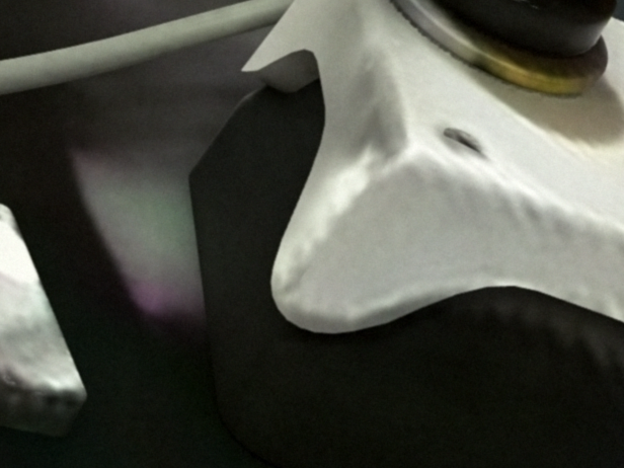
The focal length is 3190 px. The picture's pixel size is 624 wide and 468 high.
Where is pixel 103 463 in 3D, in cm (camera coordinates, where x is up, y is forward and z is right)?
(-3.3, 45.5, -3.0)

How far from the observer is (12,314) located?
45.9 cm

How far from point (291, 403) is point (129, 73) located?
0.324 ft

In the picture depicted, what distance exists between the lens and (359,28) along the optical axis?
48.3 centimetres

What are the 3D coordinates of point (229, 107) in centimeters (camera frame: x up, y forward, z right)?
(2.2, 55.6, -1.4)

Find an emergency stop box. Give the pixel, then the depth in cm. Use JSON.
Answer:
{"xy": [475, 163], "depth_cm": 45.7}

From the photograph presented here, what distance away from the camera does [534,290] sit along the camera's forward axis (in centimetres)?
46.8

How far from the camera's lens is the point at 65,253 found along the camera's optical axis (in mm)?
494

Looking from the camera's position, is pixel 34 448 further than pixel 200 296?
No

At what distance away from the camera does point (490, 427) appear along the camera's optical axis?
477mm

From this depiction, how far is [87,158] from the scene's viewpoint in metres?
0.520

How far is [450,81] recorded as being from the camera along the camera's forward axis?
1.561 ft

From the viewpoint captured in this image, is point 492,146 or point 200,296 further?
point 200,296

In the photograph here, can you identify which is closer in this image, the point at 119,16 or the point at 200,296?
the point at 200,296

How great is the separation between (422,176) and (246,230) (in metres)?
0.053

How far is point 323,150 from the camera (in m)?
0.472
